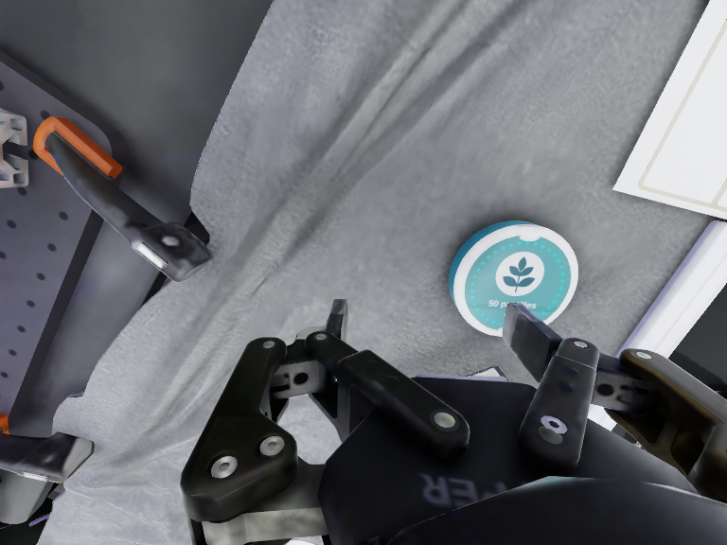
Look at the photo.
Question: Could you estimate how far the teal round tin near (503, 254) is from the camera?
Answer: about 18.2 centimeters

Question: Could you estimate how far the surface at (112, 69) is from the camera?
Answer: about 16.9 centimeters

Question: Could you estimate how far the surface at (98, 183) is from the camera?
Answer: about 16.1 centimeters

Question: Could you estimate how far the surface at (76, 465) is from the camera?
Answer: about 23.8 centimeters

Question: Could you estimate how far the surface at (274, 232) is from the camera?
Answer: about 19.2 centimeters

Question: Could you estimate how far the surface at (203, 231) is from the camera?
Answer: about 21.6 centimeters

